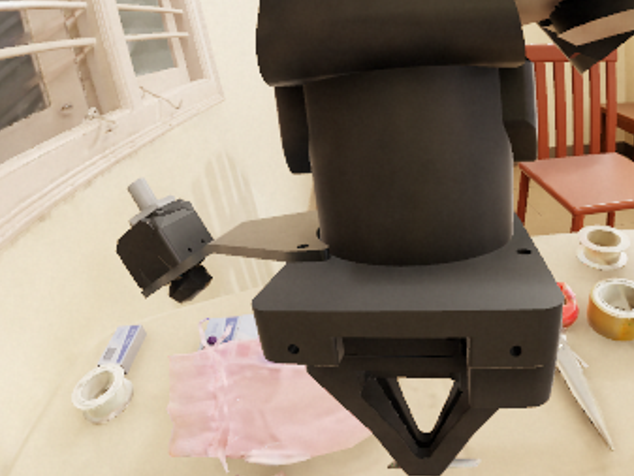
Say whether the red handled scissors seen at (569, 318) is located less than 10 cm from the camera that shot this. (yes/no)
No
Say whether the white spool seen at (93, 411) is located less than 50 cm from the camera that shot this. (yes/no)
Yes
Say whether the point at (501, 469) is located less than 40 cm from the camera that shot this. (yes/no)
Yes
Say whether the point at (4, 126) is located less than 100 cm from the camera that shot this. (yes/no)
Yes
